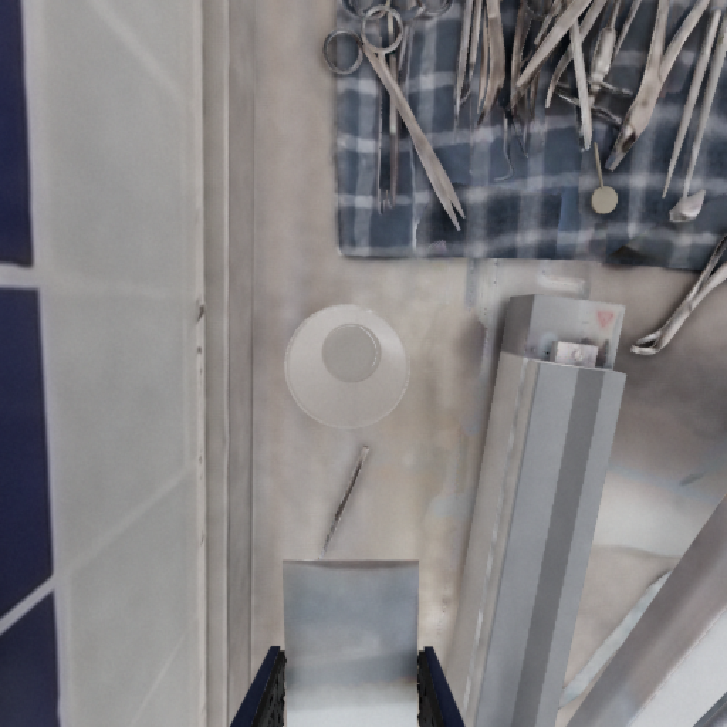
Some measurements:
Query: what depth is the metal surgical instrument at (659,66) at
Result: 11.4 inches
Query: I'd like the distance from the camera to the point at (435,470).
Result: 13.2 inches
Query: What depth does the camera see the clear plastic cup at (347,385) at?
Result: 12.4 inches
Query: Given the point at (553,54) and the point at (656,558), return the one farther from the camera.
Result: The point at (656,558)
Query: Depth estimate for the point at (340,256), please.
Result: 12.4 inches
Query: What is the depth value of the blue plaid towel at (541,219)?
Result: 12.2 inches
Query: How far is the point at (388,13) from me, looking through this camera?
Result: 11.4 inches
